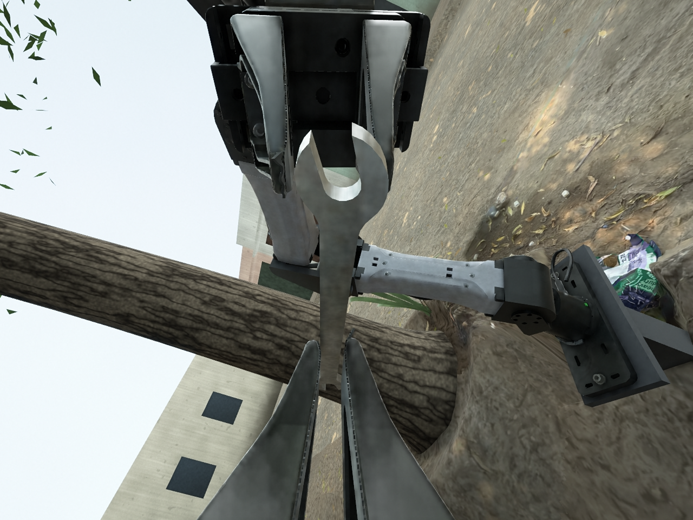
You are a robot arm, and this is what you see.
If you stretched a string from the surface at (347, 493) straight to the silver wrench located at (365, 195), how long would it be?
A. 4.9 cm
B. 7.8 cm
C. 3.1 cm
B
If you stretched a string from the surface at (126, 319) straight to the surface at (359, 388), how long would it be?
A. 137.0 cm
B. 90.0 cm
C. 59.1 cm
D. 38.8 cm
B
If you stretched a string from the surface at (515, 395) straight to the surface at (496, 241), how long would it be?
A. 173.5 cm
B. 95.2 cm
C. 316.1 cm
B
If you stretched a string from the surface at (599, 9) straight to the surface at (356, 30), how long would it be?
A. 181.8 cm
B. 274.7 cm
A
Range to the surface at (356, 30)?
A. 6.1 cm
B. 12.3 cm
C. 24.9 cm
B
